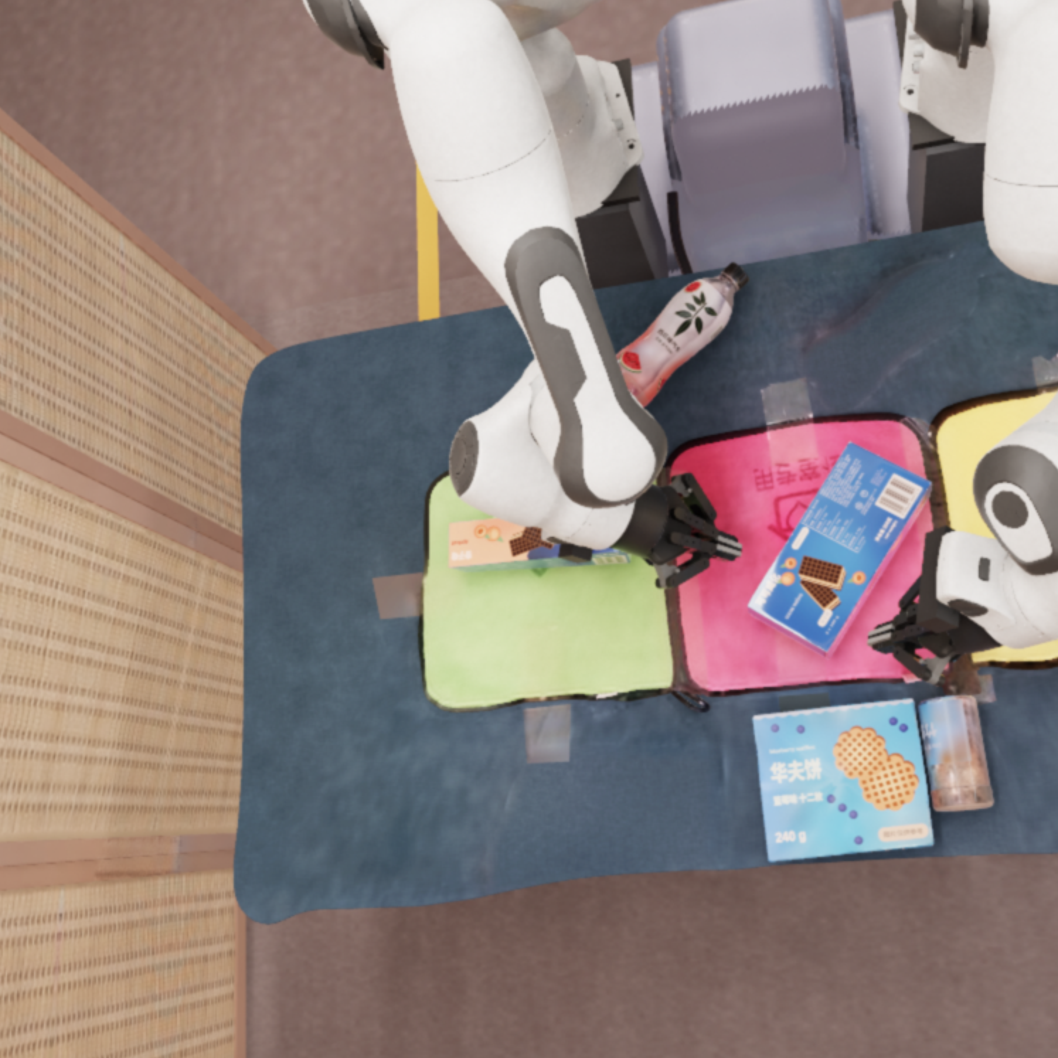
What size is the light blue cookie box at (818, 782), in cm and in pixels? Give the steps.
True size ≈ 16.4 cm
Edges: (760, 789), (924, 771)
Size in the image = √((924 - 760)² + (789 - 771)²) = 165 px
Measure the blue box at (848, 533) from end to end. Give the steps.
True size ≈ 21.8 cm
Edges: (786, 635), (892, 463)
Size in the image = √((892 - 786)² + (635 - 463)²) = 202 px
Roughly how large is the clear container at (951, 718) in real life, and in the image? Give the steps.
True size ≈ 9.0 cm
Edges: (945, 697), (960, 787)
Size in the image = √((960 - 945)² + (787 - 697)²) = 91 px
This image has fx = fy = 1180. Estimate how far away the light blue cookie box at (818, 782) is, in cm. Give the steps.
Distance = focal length · true size / size in the image = 1180 · 16.4 / 165 = 117.3 cm
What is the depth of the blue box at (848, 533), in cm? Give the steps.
Distance = focal length · true size / size in the image = 1180 · 21.8 / 202 = 127.3 cm
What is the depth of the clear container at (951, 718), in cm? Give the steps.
Distance = focal length · true size / size in the image = 1180 · 9.0 / 91 = 116.7 cm
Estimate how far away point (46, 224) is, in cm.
169.5
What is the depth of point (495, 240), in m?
0.916
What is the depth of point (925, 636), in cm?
112.7
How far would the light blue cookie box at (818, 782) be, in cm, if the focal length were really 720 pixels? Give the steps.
Distance = focal length · true size / size in the image = 720 · 16.4 / 165 = 71.6 cm
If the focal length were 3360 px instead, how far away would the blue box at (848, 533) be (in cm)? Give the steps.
Distance = focal length · true size / size in the image = 3360 · 21.8 / 202 = 362.6 cm
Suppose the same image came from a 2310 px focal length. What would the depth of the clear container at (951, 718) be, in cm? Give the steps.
Distance = focal length · true size / size in the image = 2310 · 9.0 / 91 = 228.5 cm
